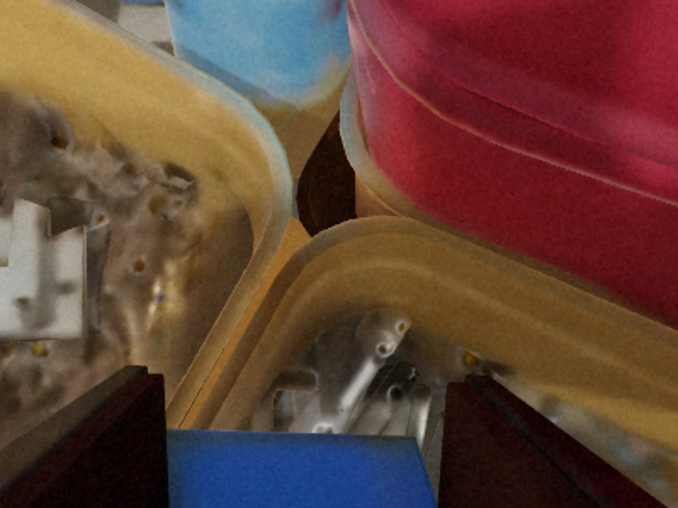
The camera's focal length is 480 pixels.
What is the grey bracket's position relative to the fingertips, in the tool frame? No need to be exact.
left by 9 cm / up by 1 cm / forward by 8 cm

